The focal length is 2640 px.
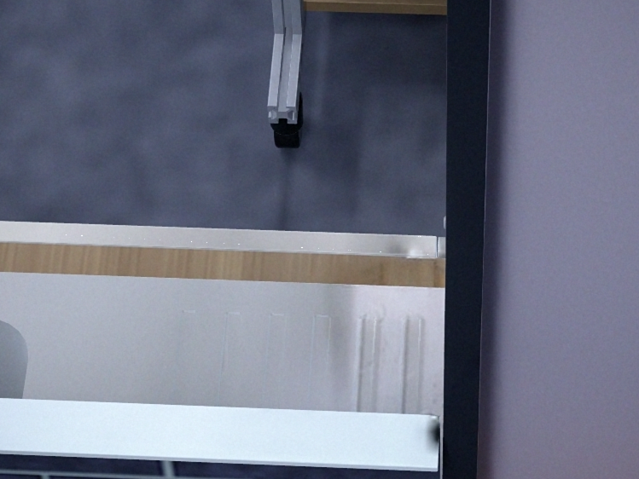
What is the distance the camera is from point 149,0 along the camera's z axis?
1986mm

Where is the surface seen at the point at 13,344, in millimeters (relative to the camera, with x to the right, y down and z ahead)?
(-131, 45, 1124)

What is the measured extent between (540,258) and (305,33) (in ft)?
3.456

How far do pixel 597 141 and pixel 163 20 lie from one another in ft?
3.726

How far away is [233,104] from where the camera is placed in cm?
192.7

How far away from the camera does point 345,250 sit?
4.158ft

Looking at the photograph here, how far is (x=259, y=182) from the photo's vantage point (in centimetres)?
188.6

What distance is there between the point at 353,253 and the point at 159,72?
705 mm

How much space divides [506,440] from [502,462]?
1.8 centimetres

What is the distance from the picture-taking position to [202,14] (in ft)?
6.483

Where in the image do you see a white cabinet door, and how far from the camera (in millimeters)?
[91, 235], 1278 millimeters

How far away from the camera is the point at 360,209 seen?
1.870m

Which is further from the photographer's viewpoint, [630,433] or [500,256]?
[630,433]

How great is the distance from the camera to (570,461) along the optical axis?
1041 millimetres

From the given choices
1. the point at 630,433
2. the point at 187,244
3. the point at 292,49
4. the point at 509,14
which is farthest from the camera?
the point at 292,49

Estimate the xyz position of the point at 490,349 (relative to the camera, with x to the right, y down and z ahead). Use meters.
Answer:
(0.063, 0.041, 0.976)

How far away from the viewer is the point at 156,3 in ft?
6.507

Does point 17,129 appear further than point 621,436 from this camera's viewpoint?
Yes
